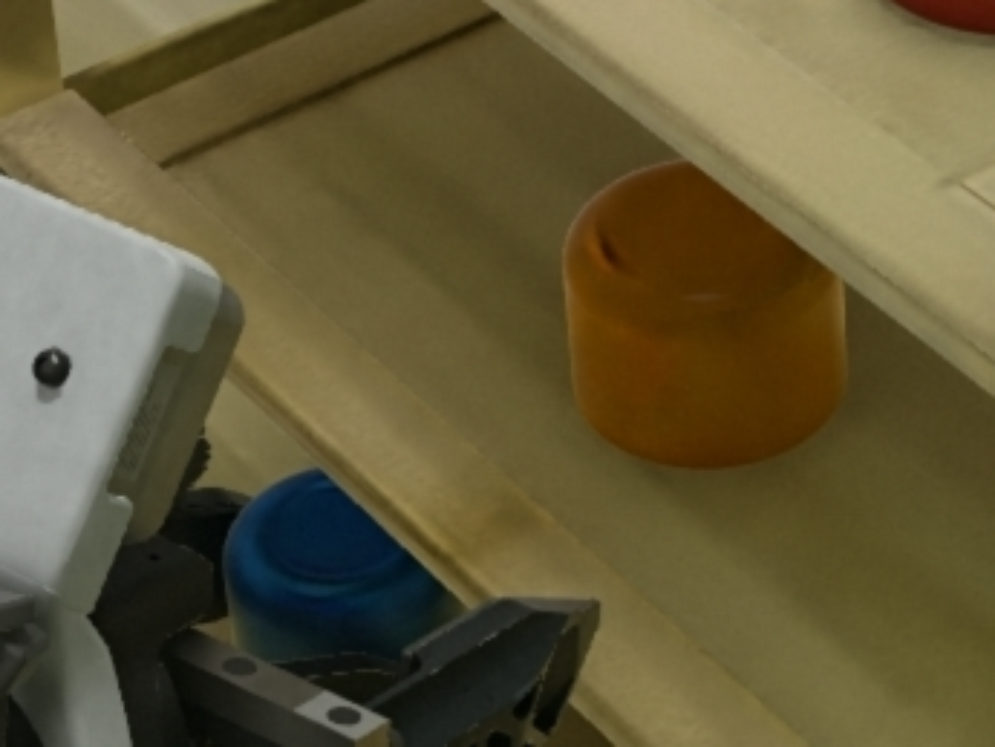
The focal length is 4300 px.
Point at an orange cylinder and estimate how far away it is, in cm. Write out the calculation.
Position in the image: (635, 410)
Edges: (573, 378), (847, 369)
Size in the image = √((847 - 573)² + (378 - 369)²) = 274 px
Physical size ≈ 5.1 cm
Distance = focal length · physical size / size in the image = 4300 · 5.1 / 274 = 80.0 cm
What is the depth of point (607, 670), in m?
0.75
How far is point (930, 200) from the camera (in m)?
0.63
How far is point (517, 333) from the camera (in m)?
0.84
